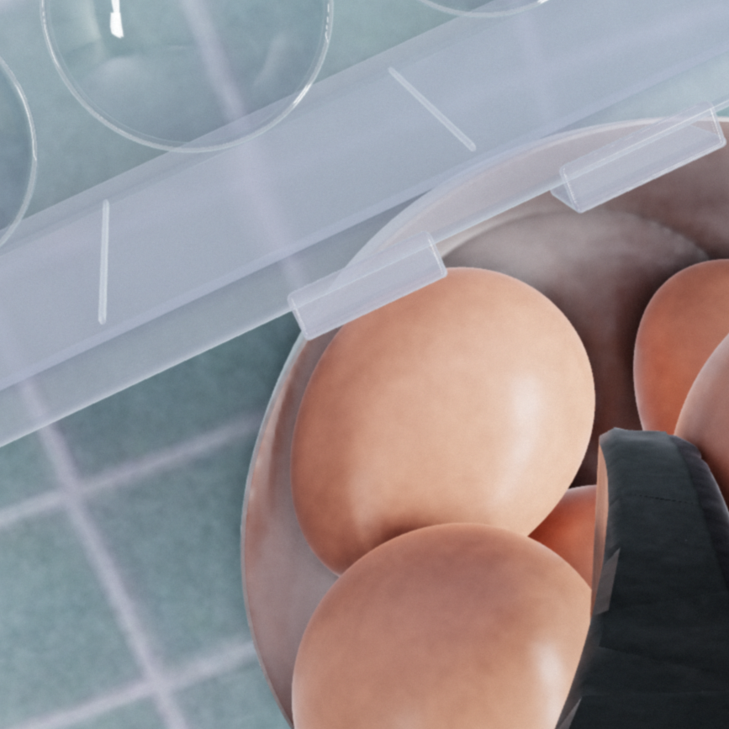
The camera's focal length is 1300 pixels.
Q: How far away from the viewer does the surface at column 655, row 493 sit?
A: Around 9.9 cm.
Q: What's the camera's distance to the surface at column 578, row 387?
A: Around 18.8 cm.
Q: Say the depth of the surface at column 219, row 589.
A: Around 22.8 cm.
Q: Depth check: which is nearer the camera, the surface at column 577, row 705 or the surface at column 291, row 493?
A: The surface at column 577, row 705.
